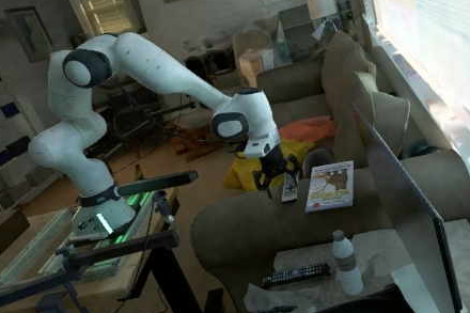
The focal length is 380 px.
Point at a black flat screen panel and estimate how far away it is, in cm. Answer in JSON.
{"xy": [426, 297], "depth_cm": 96.8}
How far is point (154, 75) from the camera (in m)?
1.002
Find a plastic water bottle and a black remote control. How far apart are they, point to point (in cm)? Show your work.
Plastic water bottle: pixel (350, 284), depth ≈ 101.8 cm
Black remote control: pixel (302, 275), depth ≈ 112.5 cm
Gap in the image plane ≈ 12.6 cm
Depth gap = 112.5 − 101.8 = 10.7 cm
Straight-line distance = √(gap in the image plane² + depth gap²) = √(12.6² + 10.7²) = 16.5 cm
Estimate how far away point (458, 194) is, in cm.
117.3
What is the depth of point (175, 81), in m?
1.039
